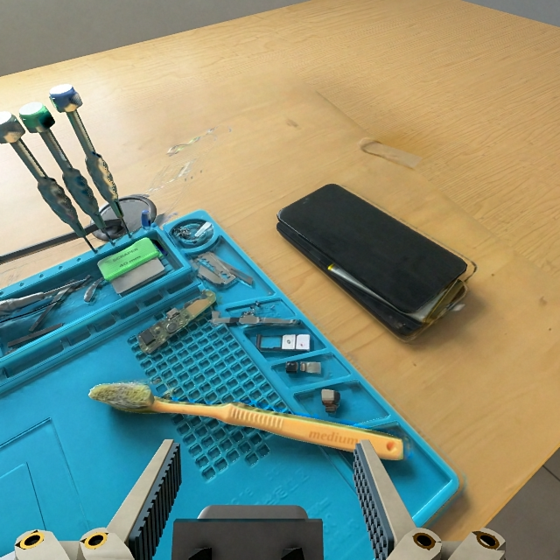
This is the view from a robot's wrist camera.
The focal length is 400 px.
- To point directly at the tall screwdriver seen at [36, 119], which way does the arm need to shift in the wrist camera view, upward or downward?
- It has to go up to point at the tall screwdriver seen at [36, 119].
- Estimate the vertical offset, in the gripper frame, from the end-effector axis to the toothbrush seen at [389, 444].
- The gripper's vertical error to the toothbrush seen at [389, 444], expressed in its own frame, is 0.02 meters down.
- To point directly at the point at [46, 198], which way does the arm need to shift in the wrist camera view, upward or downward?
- It has to go up to point at the point at [46, 198].
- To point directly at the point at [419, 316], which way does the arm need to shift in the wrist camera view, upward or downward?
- It has to go up to point at the point at [419, 316].
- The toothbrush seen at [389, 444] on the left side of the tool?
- no
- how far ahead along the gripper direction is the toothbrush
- 0.04 meters along the approach axis.
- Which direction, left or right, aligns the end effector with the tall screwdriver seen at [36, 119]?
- Left for the tall screwdriver seen at [36, 119].
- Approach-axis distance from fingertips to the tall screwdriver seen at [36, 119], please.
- Estimated 0.08 meters.
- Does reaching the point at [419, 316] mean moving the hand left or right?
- Right!
